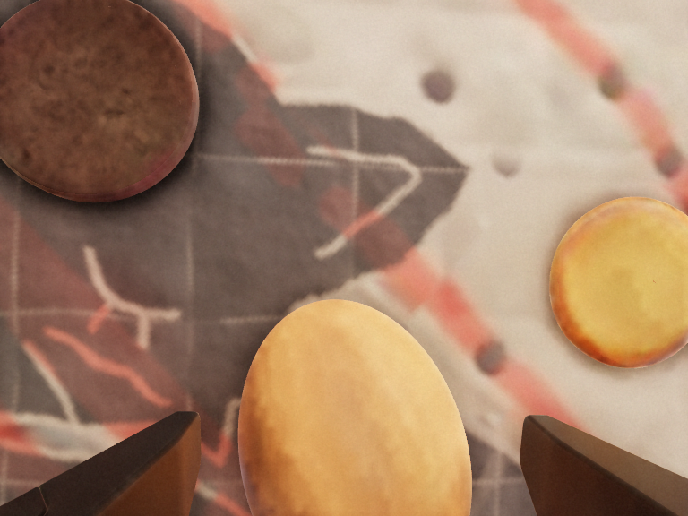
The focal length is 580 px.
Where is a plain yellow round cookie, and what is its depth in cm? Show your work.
Position in the image: (629, 239)
Edges: (618, 199), (618, 367)
Span in pixels = 367 - 199 = 168 px
True span ~ 4.1 cm
Depth = focal length * true span / span in pixels = 580 * 4.1 / 168 = 14.2 cm
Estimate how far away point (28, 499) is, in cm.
6.8
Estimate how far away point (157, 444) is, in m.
0.087
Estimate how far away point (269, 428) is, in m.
0.099
